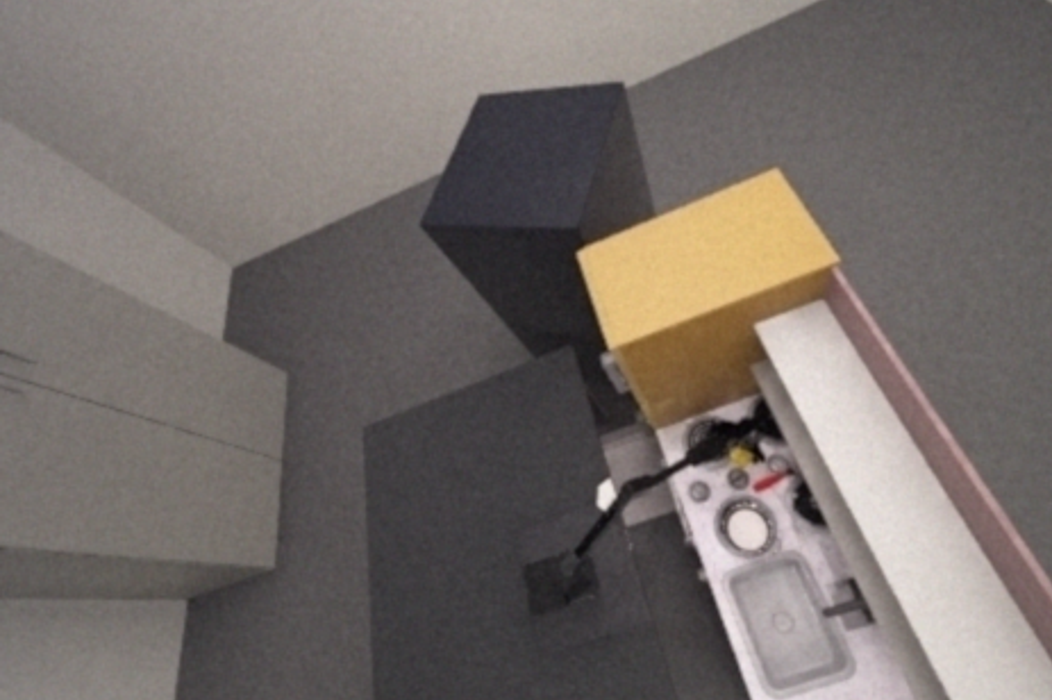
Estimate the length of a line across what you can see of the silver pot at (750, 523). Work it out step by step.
Actual span ≈ 10.0 cm
Edge pixels: (753, 504), (753, 552)
Apparent span = 552 - 504 = 48 px
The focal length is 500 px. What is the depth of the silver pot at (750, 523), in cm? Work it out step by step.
Depth = focal length * actual span / apparent span = 500 * 10.0 / 48 = 104.2 cm
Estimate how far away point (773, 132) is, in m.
2.240
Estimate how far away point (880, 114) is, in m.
2.115
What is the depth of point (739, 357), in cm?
103.6
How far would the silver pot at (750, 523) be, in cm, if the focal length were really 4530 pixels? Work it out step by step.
Depth = focal length * actual span / apparent span = 4530 * 10.0 / 48 = 943.8 cm
